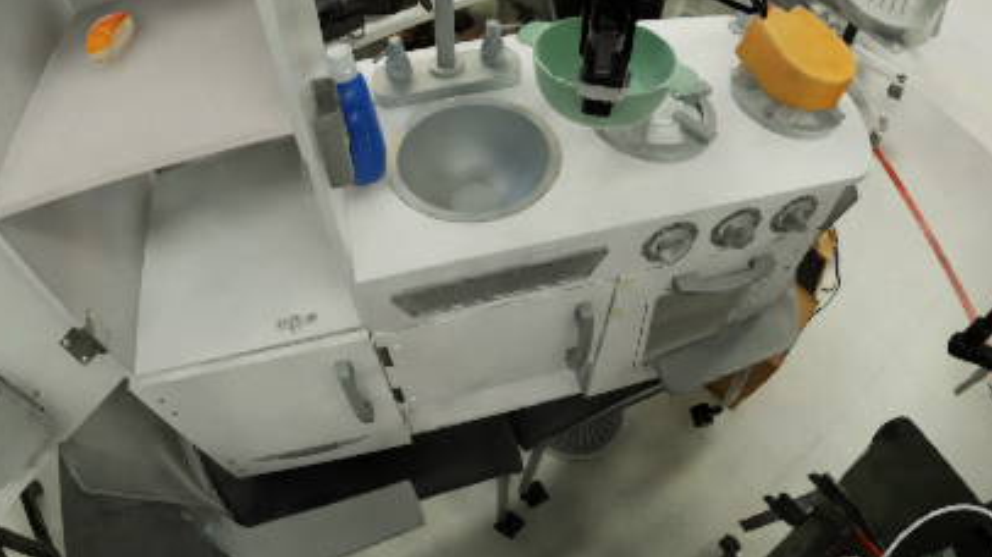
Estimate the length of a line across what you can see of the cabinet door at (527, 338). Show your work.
Actual span ~ 24.1 cm
Opposite edges: (386, 371), (605, 321)
Span in the image = sqrt((605 - 386)**2 + (371 - 321)**2) = 225 px
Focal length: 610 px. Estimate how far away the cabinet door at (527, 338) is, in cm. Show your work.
Depth = focal length * actual span / span in the image = 610 * 24.1 / 225 = 65.3 cm
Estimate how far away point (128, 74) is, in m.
0.375
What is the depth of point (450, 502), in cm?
120.0
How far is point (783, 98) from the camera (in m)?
0.575
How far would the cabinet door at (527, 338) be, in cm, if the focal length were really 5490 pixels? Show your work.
Depth = focal length * actual span / span in the image = 5490 * 24.1 / 225 = 588.0 cm
